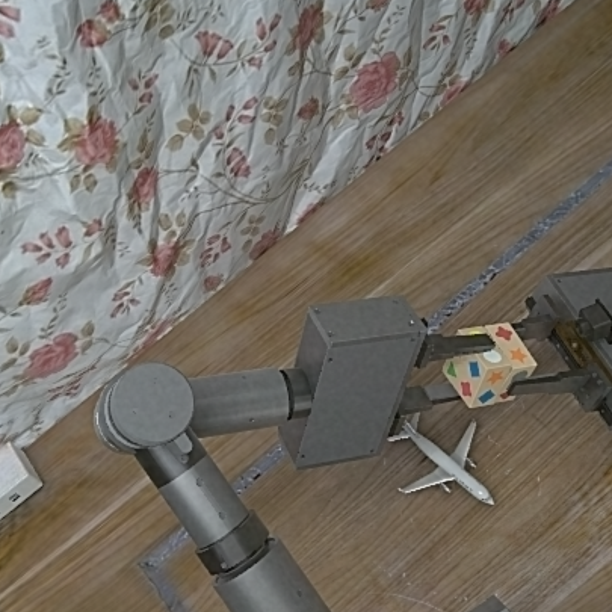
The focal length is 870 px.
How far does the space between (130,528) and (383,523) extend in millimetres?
338

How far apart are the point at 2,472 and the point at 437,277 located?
66.9 centimetres

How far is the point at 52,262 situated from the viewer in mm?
987

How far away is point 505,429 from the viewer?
1.102 m

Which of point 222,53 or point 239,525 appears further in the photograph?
point 222,53

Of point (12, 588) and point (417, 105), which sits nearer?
point (12, 588)

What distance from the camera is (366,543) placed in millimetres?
1065

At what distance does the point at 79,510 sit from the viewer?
1.172 m

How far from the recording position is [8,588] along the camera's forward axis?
1.134 m

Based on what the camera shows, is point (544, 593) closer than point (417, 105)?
Yes

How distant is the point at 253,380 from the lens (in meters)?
0.677

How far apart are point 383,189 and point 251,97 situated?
31.7 cm

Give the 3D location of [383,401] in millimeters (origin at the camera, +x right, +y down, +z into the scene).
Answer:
(62, 79, 723)

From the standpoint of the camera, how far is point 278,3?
103.0cm

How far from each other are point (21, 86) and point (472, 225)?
0.672 metres

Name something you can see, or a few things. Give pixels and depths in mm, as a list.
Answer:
- toy cube (470, 370): 761 mm
- toy airplane (440, 476): 1075 mm

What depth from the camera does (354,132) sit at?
4.231ft

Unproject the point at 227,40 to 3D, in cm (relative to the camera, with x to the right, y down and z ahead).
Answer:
(-9.3, -31.0, 102.3)
